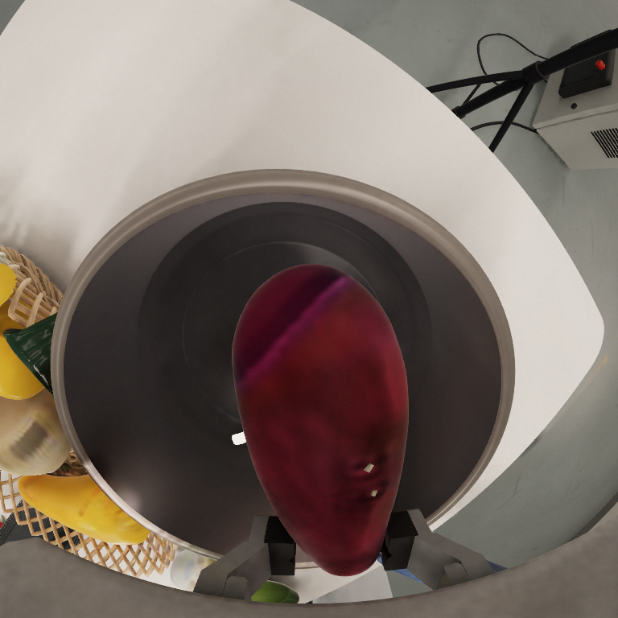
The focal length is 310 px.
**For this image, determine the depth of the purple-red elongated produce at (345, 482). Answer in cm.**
6.6 centimetres

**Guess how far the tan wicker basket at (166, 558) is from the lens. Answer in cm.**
14.9 centimetres

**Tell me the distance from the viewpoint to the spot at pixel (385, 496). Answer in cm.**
7.2 centimetres

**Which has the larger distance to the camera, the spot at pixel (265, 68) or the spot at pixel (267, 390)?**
The spot at pixel (265, 68)

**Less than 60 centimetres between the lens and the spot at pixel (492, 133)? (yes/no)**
No

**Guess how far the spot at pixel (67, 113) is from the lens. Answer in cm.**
12.4 centimetres

